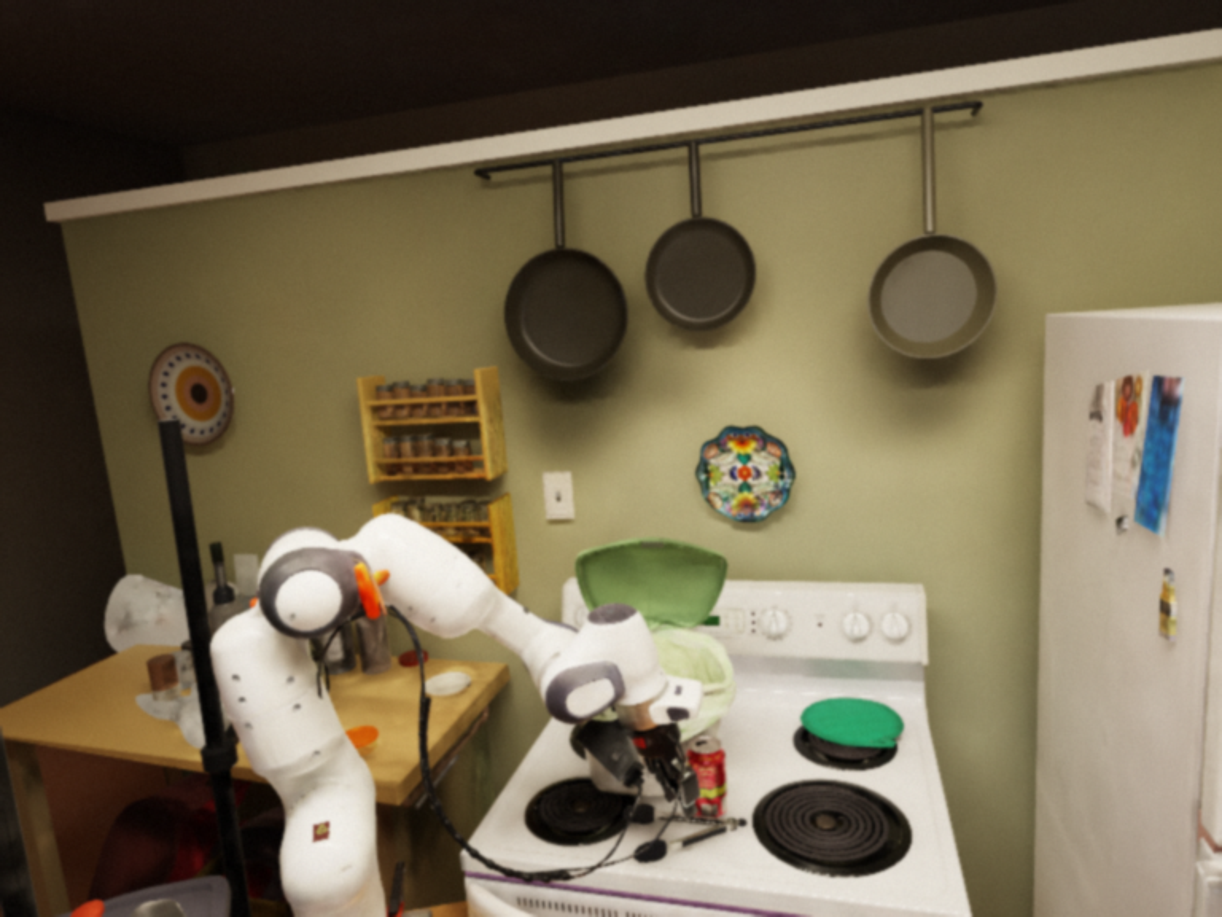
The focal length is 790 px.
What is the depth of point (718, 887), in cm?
115.2
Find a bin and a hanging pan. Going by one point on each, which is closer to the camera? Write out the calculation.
Bin: at (638, 578), depth ~ 147.7 cm
Hanging pan: at (568, 290), depth ~ 172.0 cm
Comparison: 147.7 < 172.0
Closer to the camera: bin
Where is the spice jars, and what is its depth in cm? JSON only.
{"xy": [425, 441], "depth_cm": 187.2}
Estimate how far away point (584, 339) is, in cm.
173.1
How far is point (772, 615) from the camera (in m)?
1.625
